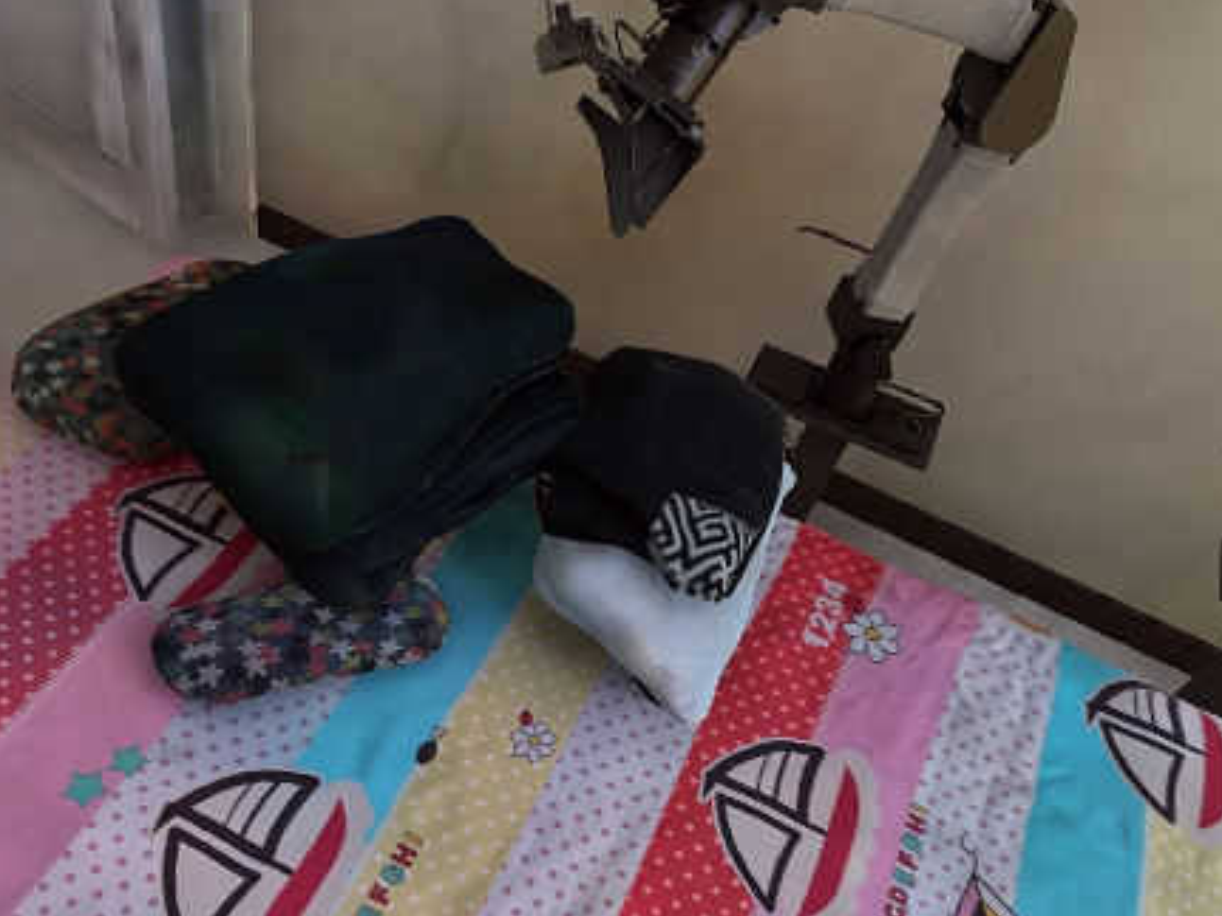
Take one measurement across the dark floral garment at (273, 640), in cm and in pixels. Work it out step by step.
Physical size: about 24.8 cm
Edges: (156, 664), (445, 606)
Size in pixels = sqrt((445 - 156)^2 + (664 - 606)^2) = 295 px
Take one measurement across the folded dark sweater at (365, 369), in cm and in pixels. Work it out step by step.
Physical size: about 23.8 cm
Edges: (266, 261), (450, 460)
Size in pixels = sqrt((450 - 266)^2 + (460 - 261)^2) = 271 px
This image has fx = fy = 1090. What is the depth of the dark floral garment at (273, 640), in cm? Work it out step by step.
Distance from the camera = focal length * physical size / size in pixels = 1090 * 24.8 / 295 = 91.6 cm
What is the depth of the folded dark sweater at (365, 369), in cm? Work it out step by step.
Distance from the camera = focal length * physical size / size in pixels = 1090 * 23.8 / 271 = 95.7 cm
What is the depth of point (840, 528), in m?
1.881
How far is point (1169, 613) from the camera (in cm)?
174.8
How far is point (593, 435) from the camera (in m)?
0.951
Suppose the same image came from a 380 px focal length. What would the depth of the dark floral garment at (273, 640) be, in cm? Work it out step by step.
Distance from the camera = focal length * physical size / size in pixels = 380 * 24.8 / 295 = 31.9 cm
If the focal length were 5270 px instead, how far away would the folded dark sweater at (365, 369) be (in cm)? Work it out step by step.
Distance from the camera = focal length * physical size / size in pixels = 5270 * 23.8 / 271 = 462.8 cm
